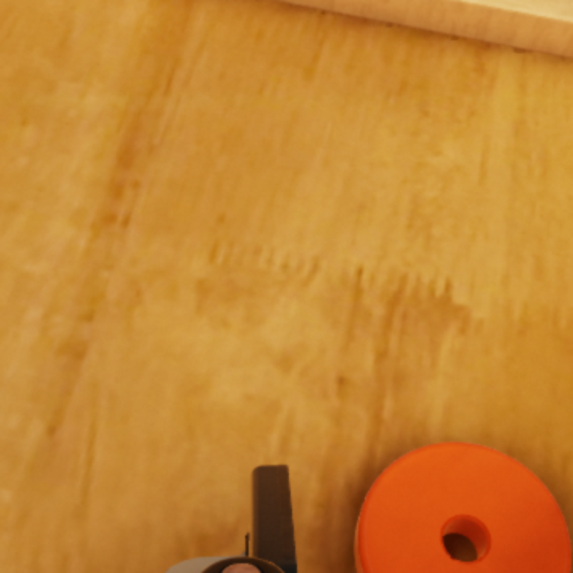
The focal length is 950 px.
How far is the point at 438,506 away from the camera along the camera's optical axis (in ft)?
0.547

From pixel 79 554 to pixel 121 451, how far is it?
21mm

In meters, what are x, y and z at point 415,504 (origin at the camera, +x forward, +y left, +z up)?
(0.167, -0.023, -0.039)

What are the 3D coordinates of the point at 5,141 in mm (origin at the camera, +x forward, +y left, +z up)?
(220, 65, 33)

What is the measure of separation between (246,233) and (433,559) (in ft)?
0.271

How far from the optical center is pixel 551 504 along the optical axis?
0.549 ft

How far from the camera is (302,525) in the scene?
0.571ft

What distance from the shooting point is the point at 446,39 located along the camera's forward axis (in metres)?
0.241

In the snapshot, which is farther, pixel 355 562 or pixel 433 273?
pixel 433 273

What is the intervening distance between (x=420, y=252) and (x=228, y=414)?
5.6cm

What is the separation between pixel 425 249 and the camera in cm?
20.7

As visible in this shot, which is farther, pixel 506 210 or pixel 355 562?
pixel 506 210

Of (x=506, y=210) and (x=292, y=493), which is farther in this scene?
(x=506, y=210)

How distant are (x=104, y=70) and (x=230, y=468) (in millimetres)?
107

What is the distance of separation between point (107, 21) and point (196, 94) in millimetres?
33

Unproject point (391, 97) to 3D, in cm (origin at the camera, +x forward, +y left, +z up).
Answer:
(23.0, -2.5, 4.5)

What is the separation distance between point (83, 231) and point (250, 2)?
8.0 centimetres

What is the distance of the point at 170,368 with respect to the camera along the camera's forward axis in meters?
0.191

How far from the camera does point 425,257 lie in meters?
0.206

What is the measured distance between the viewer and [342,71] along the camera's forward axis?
0.234m

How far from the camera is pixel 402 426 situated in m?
0.185
